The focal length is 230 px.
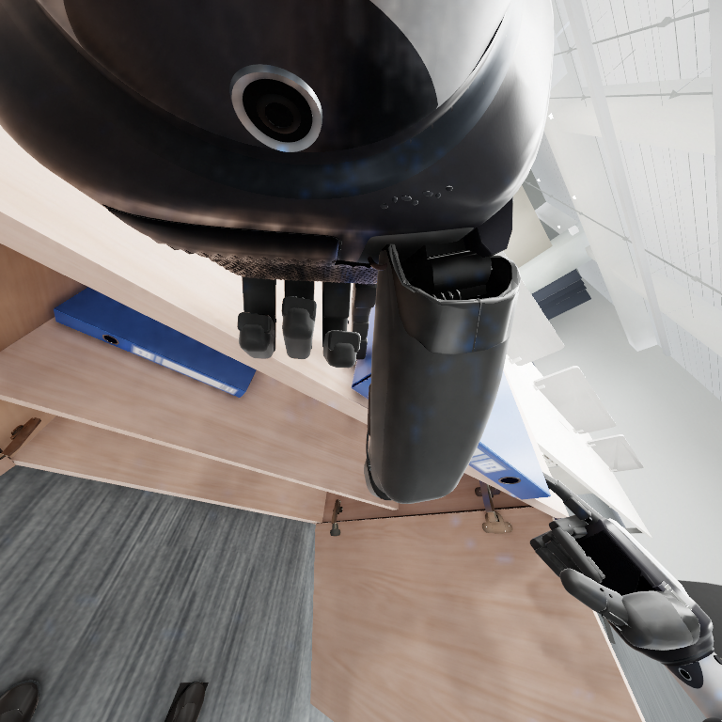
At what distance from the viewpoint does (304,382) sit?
174 mm

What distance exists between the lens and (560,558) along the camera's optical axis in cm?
29.5

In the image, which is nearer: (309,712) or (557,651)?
(557,651)

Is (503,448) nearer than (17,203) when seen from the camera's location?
No

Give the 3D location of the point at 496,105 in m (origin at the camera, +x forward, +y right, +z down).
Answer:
(0.032, 0.019, -0.035)

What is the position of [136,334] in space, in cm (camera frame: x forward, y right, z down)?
(42.6, -41.4, -5.0)

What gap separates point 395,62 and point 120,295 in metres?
0.17

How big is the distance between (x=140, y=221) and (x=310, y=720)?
1308 millimetres

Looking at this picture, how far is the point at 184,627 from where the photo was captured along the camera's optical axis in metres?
0.63

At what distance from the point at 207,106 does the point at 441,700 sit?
2.860 feet

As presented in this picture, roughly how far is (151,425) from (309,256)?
525mm

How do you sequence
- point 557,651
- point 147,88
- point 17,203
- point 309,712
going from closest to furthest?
point 147,88 → point 17,203 → point 557,651 → point 309,712

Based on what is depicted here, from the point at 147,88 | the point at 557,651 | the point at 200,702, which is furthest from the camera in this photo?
the point at 200,702

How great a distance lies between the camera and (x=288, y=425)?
0.58 m

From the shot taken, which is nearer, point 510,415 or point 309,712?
point 510,415

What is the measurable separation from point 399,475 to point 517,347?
71.31 inches

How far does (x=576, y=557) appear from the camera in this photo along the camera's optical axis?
27.6 cm

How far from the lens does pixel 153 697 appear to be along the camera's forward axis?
0.55 meters

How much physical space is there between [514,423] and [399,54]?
0.40 m

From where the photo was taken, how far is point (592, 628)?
36.8cm

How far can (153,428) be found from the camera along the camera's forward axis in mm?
411

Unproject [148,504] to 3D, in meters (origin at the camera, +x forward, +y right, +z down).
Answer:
(0.685, -0.633, 0.426)

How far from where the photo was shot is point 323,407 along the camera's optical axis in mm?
687
